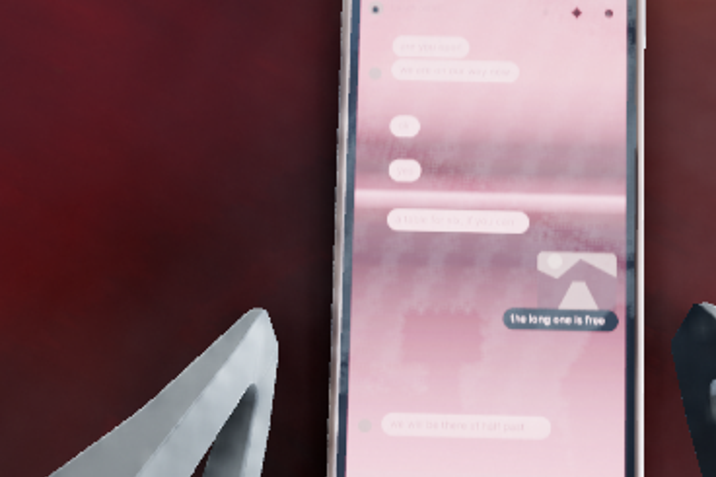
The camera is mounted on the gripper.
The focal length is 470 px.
Query: How far does the hand have to reach forward to get level with the smartphone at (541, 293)? Answer in a sentence.
Result: Only counting the approach direction, the smartphone is forward of the fingertip plane by 0.014 m.
Query: How far does the hand have to reach forward to get level with the spot at (393, 158)? Answer in a sentence.
Result: Only counting the approach direction, the spot at (393, 158) is forward of the fingertip plane by 0.039 m.
Query: How far does the hand have to reach forward to get level with the spot at (471, 242)? Answer in a sentence.
Result: Only counting the approach direction, the spot at (471, 242) is forward of the fingertip plane by 0.023 m.
Query: How far does the hand have to reach forward to get level with the spot at (357, 189)? Answer in a sentence.
Result: Only counting the approach direction, the spot at (357, 189) is forward of the fingertip plane by 0.033 m.
Query: Which way, and how far, should the hand shift sideways to be centered on the smartphone? Answer in a sentence.
Result: The lateral offset of the smartphone from the gripper fingertips is 0.018 m to the right.
